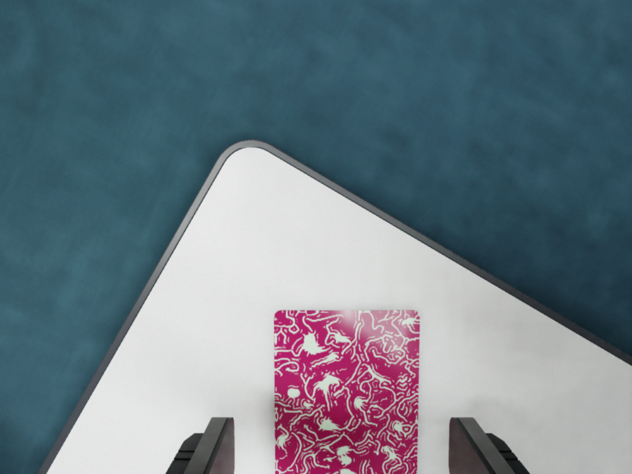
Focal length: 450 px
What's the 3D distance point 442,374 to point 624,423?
About 7.5cm
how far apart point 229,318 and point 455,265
About 8.9cm
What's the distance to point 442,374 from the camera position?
About 17.7cm
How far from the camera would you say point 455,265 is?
About 17.4cm
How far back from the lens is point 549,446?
About 18.0cm
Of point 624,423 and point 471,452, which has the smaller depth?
Point 471,452
